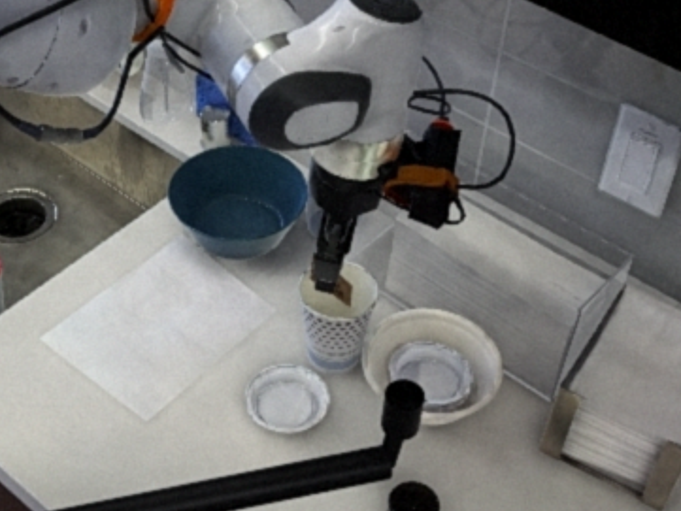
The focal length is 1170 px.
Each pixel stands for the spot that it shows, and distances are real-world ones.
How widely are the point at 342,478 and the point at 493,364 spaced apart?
0.603m

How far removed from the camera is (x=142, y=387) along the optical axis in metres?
1.314

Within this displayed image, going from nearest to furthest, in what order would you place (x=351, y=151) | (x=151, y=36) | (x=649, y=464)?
(x=151, y=36)
(x=351, y=151)
(x=649, y=464)

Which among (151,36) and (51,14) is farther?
(151,36)

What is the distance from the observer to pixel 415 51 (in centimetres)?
102.2

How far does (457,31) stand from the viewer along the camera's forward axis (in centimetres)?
130.5

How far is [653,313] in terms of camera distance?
1.283 metres

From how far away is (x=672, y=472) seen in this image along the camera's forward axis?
1197 mm

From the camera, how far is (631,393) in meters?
1.229

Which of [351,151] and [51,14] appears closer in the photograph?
[51,14]

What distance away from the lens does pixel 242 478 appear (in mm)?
722

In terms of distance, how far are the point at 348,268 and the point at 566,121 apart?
285 millimetres

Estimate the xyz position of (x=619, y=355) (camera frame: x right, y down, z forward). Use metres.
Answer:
(0.293, 0.106, 1.261)

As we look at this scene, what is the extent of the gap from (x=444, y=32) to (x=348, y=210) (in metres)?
0.290

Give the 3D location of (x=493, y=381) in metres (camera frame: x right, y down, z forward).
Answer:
(0.165, 0.137, 1.288)

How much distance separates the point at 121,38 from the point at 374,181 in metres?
0.342

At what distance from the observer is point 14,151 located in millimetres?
1843
